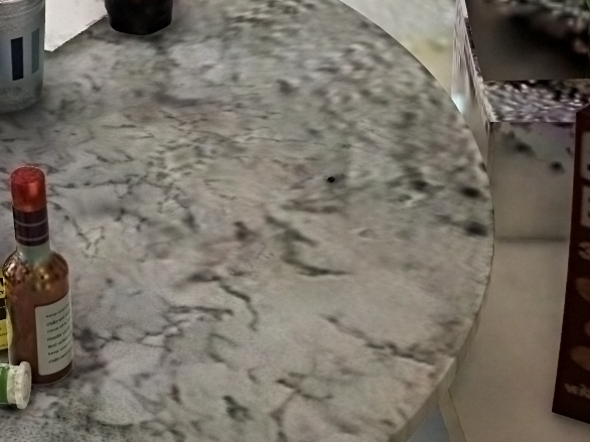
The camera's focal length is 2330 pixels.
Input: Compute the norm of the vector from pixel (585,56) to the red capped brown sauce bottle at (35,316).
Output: approx 0.80 metres
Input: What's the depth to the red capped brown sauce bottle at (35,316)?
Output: I'd estimate 1.72 metres.
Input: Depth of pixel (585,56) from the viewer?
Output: It's about 2.32 metres away.
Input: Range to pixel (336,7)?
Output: Looks like 2.22 metres.
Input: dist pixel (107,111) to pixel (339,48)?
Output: Straight line: 0.24 metres.
